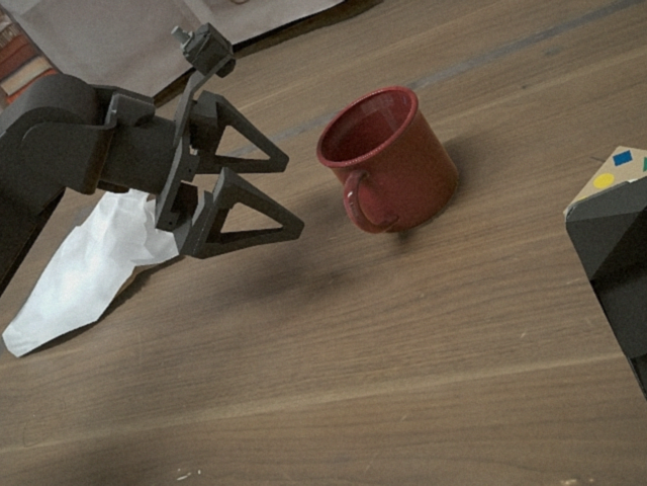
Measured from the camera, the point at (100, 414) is 0.69 meters away.
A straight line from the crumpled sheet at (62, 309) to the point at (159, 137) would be 0.30 meters long.
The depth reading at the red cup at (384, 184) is 0.60 meters.
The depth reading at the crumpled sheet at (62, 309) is 0.81 meters.
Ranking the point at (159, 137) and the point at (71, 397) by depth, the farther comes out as the point at (71, 397).
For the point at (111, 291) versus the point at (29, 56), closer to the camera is the point at (111, 291).
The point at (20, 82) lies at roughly 1.18 meters from the camera.
